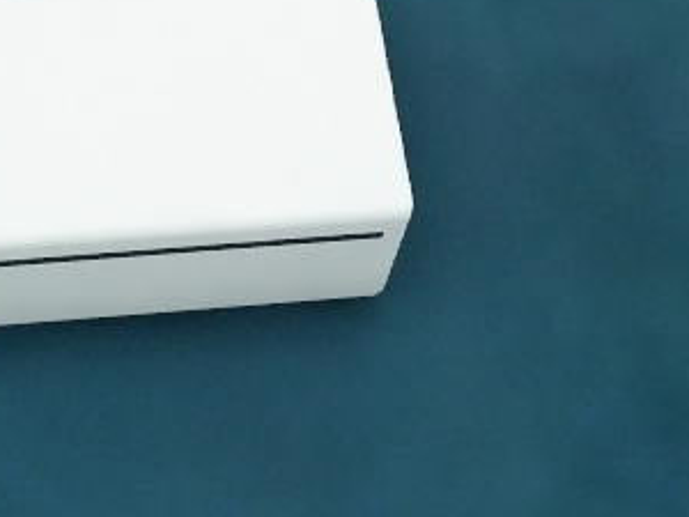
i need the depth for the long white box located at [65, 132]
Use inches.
11.1 inches

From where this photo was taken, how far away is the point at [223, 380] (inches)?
11.7 inches

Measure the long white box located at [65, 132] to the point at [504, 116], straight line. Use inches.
2.3 inches

